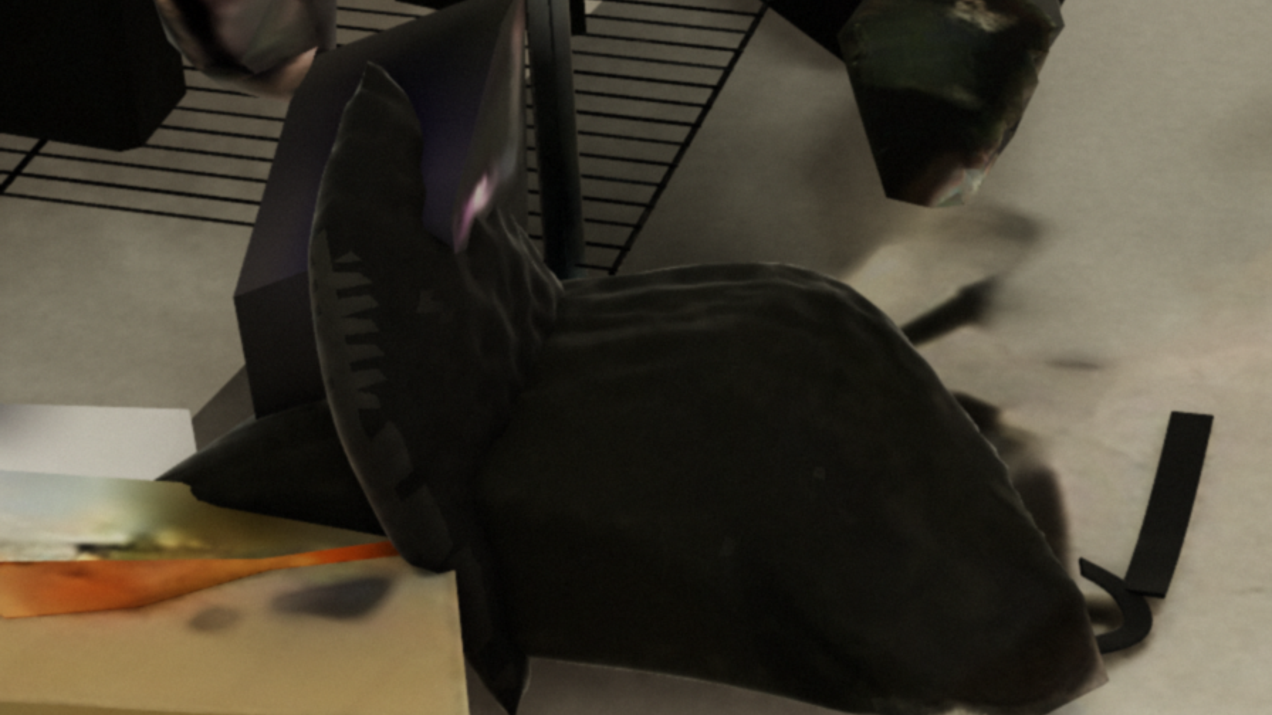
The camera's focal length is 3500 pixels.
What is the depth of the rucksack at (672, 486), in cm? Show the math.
Physical size ≈ 45.4 cm
Opposite edges: (315, 337), (1105, 668)
Size in the image = √((1105 − 315)² + (668 − 337)²) = 857 px
Depth = focal length × physical size ÷ size in the image = 3500 × 45.4 ÷ 857 = 185.4 cm
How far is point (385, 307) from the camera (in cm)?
178.9
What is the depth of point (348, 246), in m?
1.793
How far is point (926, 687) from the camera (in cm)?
182.2
